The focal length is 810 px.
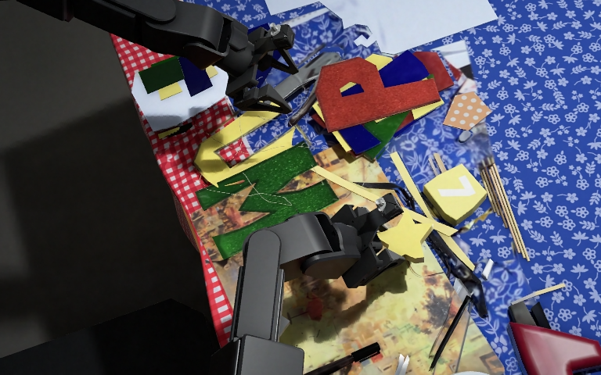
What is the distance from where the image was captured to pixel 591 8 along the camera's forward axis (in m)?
1.435

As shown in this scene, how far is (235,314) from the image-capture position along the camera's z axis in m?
0.976

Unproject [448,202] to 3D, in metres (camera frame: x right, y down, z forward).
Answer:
(0.230, 0.024, 1.267)

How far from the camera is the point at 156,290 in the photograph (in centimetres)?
210.6

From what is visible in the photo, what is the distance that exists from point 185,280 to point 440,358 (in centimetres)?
106.4

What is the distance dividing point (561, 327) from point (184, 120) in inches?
28.00

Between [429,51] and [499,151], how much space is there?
0.237 metres

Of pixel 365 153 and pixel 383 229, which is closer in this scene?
pixel 383 229

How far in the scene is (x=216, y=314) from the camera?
1256 mm

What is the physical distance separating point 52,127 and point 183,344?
95.2 centimetres

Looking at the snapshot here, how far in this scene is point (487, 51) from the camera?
142.1 cm

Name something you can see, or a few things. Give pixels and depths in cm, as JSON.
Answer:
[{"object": "glossy black strip", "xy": [475, 282], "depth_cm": 121.6}, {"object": "pale yellow strip", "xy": [325, 173], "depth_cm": 133.9}, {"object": "white flat cutout", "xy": [172, 114], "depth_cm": 143.9}, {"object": "red foam letter", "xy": [327, 98], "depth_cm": 138.6}, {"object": "yellow star", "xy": [405, 232], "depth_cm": 118.1}]

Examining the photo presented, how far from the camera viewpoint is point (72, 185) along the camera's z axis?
7.535 ft

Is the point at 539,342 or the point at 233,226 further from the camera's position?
the point at 233,226

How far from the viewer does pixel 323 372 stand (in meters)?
1.169

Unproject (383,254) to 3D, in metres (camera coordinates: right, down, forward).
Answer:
(0.114, 0.091, 1.109)

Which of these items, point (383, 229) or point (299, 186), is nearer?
point (383, 229)

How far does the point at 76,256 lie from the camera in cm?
218.6
